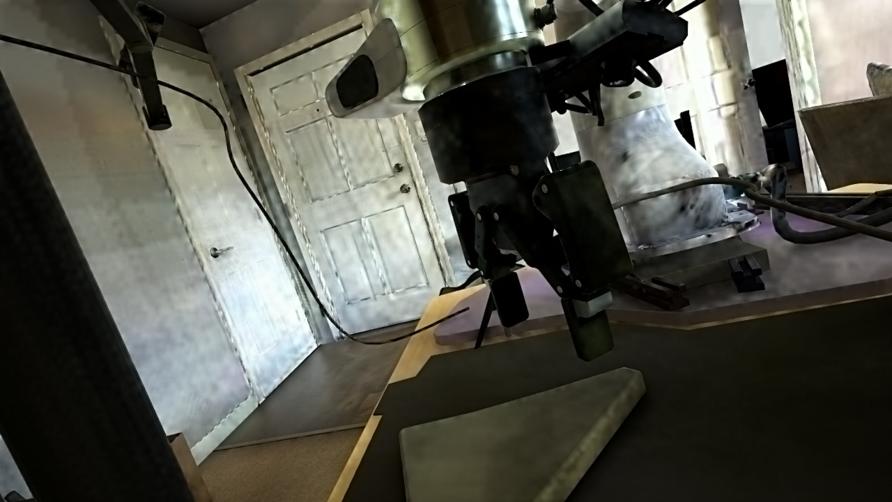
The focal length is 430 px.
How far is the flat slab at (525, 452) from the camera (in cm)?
26.5
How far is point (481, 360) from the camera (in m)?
0.443
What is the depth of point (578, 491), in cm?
24.0
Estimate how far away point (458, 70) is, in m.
0.231
